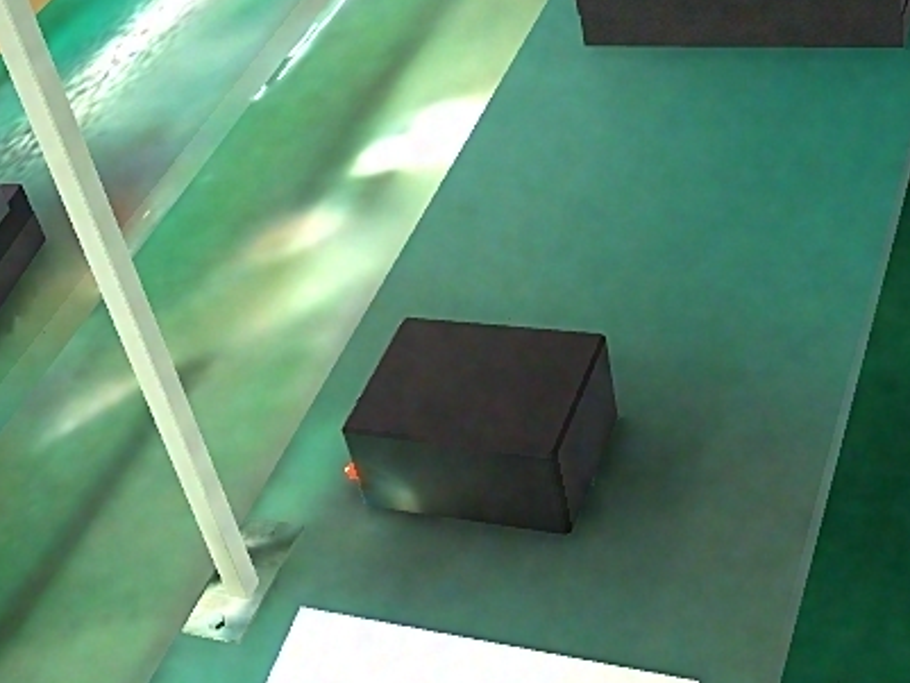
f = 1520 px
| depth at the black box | 98.2 cm |
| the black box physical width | 17.2 cm |
